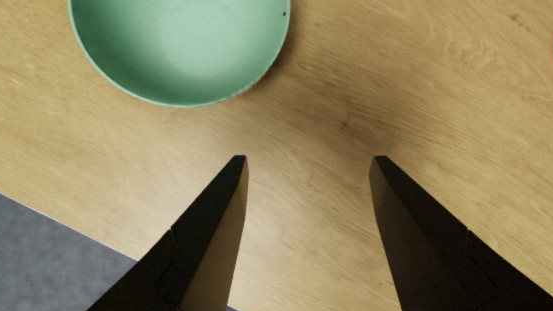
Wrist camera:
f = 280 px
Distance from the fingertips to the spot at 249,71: 16.6 cm.
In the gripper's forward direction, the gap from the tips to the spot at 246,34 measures 19.0 cm.
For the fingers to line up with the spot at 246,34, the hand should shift 4.7 cm to the left.
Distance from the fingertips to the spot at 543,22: 35.6 cm.
